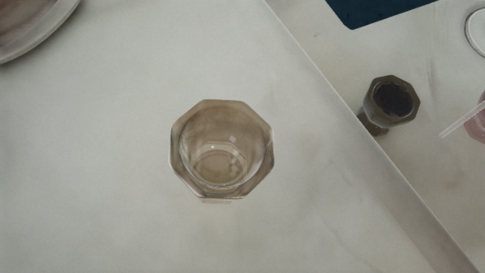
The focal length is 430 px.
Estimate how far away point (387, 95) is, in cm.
27.3
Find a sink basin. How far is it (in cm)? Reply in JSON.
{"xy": [336, 112], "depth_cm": 18.4}
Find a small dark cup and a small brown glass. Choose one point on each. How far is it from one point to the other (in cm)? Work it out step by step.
Small dark cup: at (387, 92), depth ≈ 27.4 cm
Small brown glass: at (228, 165), depth ≈ 15.5 cm
Offset in the image plane ≈ 10.6 cm
Depth offset = 27.4 - 15.5 = 11.9 cm
Distance = √(offset in the image plane² + depth offset²) = √(10.6² + 11.9²) = 15.9 cm
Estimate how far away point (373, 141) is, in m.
0.18
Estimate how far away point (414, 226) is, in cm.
16.8
